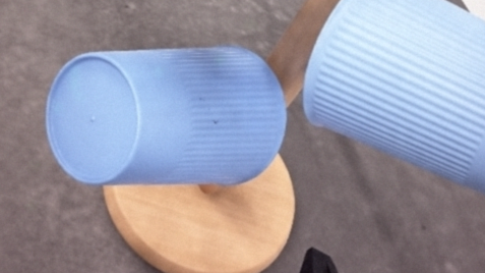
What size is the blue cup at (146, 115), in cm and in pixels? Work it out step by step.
Physical size ≈ 12.9 cm
Opposite edges: (46, 115), (286, 115)
Size in the image = 286 - 46 = 240 px
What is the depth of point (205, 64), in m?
0.279
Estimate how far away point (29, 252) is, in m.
0.354
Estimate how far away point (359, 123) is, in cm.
24.7
